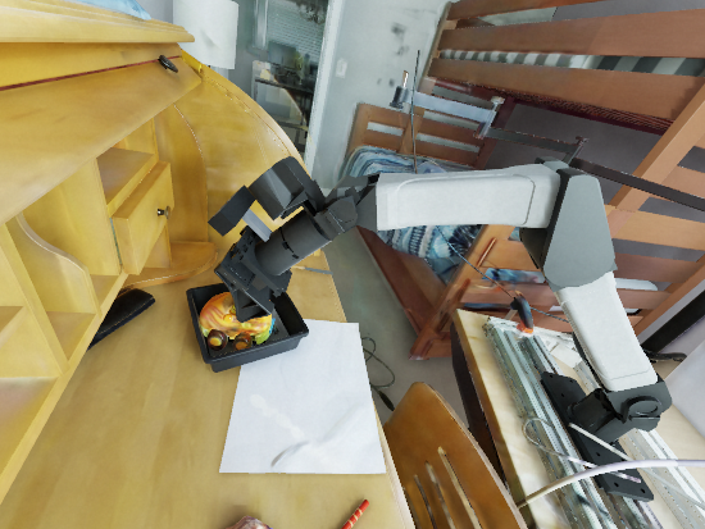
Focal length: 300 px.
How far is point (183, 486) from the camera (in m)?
0.35
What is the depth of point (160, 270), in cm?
60.3
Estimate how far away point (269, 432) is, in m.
0.41
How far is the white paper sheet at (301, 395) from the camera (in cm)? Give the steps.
True size ≈ 21.6 cm
Endpoints: (236, 395), (371, 397)
Apparent size = √((371 - 236)² + (397 - 395)²) = 135 px
Depth = focal length × true size / apparent size = 300 × 21.6 / 135 = 48.0 cm
